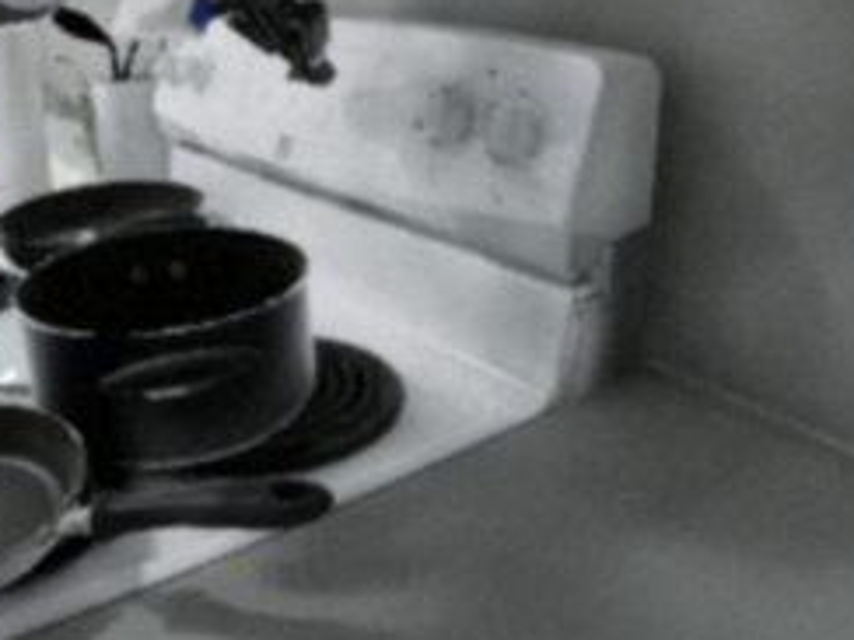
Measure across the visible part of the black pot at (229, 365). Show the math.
Actual size ≈ 20.6 cm
Edge pixels: (28, 370), (310, 309)
Size in pixels = √((310 - 28)² + (370 - 309)²) = 289 px
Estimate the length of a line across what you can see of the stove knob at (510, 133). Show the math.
Actual size ≈ 5.5 cm
Edge pixels: (501, 167), (521, 97)
Size in pixels = √((521 - 501)² + (167 - 97)²) = 73 px
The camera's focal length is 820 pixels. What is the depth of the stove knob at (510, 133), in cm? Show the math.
Distance from the camera = focal length × actual size / size in pixels = 820 × 5.5 / 73 = 61.8 cm
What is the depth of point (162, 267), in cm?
70.2
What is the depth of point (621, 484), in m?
0.540
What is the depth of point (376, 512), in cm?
51.7
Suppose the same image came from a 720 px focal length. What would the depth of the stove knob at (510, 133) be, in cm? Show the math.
Distance from the camera = focal length × actual size / size in pixels = 720 × 5.5 / 73 = 54.2 cm
